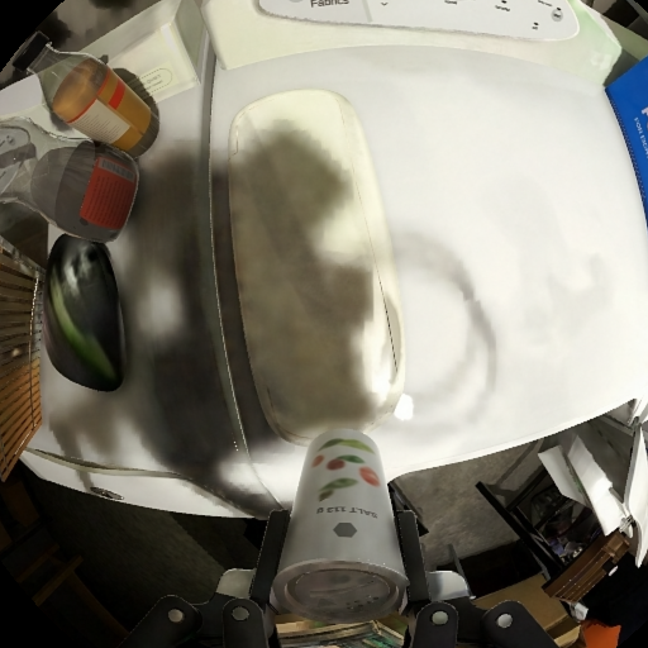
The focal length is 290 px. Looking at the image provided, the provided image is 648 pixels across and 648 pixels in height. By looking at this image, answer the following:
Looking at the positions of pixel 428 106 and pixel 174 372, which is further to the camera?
pixel 174 372

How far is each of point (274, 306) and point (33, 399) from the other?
0.405 m

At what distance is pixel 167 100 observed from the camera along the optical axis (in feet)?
0.769

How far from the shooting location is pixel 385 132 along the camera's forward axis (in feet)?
0.688

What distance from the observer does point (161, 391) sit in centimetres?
25.9

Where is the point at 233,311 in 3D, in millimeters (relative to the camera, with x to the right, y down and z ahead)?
(-76, -10, 239)

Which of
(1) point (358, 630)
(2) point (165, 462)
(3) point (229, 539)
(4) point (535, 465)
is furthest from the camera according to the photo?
(3) point (229, 539)

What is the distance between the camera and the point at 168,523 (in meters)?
1.345

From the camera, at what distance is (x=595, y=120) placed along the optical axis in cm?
17.7

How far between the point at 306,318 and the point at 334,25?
0.286 meters

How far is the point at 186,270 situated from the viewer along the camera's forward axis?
9.76 inches

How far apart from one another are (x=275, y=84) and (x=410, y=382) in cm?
30.3

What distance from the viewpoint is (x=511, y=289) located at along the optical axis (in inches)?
8.40

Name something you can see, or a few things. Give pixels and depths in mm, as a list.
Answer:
- basket (22, 313): 229 mm
- white laundry machine (294, 256): 222 mm
- syrup bottle (113, 110): 162 mm
- salt container (353, 573): 61 mm
- clear bottle (101, 172): 183 mm

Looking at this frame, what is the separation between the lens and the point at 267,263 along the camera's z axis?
8.84 inches

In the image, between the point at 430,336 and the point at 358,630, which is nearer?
the point at 430,336

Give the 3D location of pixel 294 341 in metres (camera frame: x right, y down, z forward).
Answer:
(-0.023, 0.013, 0.228)

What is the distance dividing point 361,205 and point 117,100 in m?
0.243
